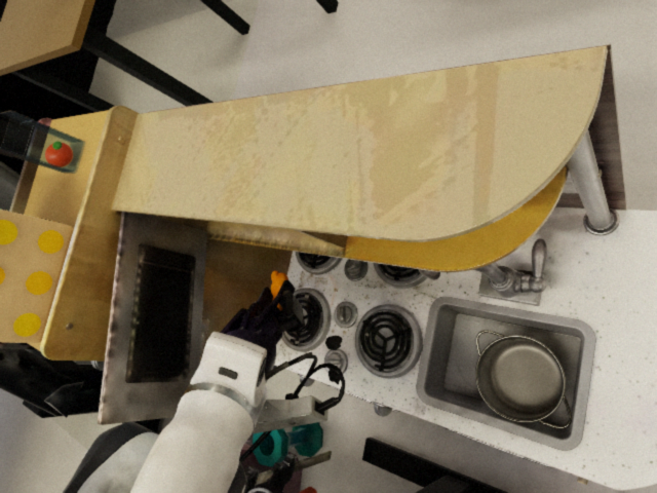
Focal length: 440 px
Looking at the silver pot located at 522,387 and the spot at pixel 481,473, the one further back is the spot at pixel 481,473.
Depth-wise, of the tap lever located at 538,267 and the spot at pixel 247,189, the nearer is the spot at pixel 247,189.
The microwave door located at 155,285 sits 68 centimetres from the camera.
